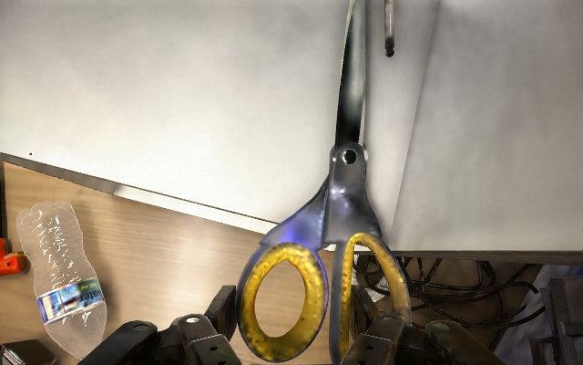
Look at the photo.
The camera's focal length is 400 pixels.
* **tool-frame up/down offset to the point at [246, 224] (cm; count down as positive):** 3
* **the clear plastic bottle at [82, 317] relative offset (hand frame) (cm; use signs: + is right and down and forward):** -23, 12, 23
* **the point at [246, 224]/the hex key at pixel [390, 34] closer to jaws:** hex key at pixel [390, 34]
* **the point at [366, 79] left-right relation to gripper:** right
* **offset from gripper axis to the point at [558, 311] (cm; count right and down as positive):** 27, 9
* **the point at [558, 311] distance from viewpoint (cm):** 40
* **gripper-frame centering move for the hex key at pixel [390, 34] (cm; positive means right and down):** 5, -14
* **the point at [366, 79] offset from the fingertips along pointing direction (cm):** 3
